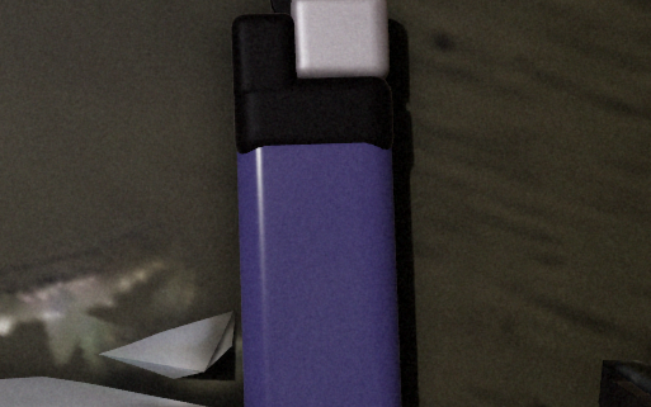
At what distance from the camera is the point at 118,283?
14.4 centimetres

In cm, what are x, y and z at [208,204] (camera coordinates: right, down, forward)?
(-1.7, 0.0, 14.5)

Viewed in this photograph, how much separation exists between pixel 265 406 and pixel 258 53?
48mm

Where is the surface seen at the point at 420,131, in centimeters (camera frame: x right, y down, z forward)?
(1.4, -1.1, 14.7)

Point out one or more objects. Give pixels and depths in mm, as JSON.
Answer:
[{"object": "purple lighter", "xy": [326, 293], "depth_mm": 133}]

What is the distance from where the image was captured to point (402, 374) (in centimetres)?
14.4

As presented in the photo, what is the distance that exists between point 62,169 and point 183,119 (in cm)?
1.9

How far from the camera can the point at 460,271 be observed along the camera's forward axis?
146 millimetres

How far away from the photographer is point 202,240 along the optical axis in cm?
14.5

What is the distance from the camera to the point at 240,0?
0.148 metres

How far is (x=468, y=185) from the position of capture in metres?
0.147

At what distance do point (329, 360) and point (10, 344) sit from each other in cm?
4.8

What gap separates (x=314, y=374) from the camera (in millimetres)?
132

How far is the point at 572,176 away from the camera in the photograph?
148 millimetres

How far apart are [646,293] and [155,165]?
0.076 meters
